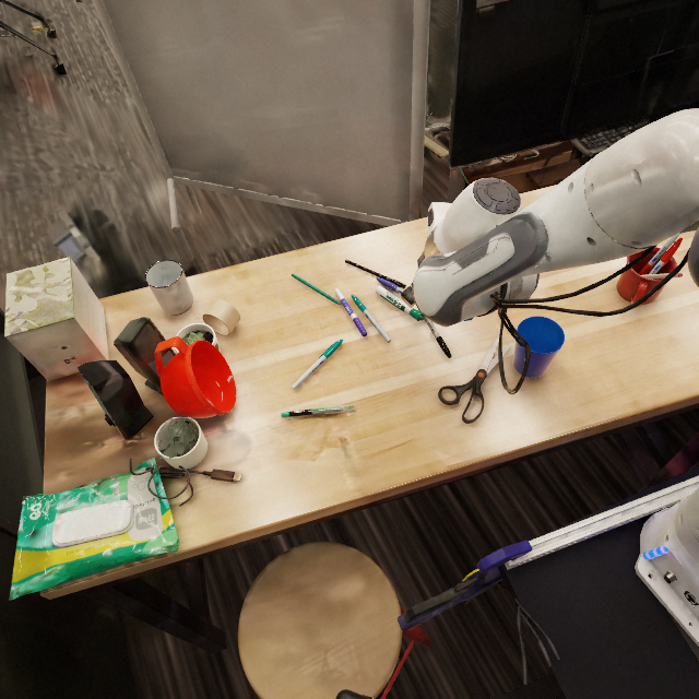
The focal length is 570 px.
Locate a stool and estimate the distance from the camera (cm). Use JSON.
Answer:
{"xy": [304, 615], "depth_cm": 114.5}

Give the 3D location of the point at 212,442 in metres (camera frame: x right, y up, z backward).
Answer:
(-0.246, -0.168, -1.020)

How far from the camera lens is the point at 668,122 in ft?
1.605

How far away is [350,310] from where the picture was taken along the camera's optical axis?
1155mm

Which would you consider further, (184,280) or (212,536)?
(184,280)

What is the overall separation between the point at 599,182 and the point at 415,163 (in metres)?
1.631

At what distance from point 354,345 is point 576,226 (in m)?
0.595

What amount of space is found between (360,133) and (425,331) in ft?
3.983

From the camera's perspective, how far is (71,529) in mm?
900

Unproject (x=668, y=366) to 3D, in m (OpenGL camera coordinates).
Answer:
(0.590, -0.031, -1.049)

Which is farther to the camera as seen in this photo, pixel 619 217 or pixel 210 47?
pixel 210 47

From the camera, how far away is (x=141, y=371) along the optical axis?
1028mm

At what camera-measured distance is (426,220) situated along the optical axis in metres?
1.306

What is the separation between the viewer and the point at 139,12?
1.986 metres

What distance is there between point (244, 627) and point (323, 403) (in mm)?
495

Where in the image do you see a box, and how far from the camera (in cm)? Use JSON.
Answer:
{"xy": [54, 308], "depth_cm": 102.2}

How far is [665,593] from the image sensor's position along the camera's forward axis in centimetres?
86.1

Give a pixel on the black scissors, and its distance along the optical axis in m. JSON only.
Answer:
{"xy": [486, 369], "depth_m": 1.058}

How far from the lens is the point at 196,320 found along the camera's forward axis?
118.2cm

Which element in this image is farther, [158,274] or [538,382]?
[158,274]

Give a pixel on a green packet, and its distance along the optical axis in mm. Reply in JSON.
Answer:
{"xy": [126, 523], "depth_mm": 911}

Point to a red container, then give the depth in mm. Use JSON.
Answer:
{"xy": [214, 391], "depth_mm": 1077}
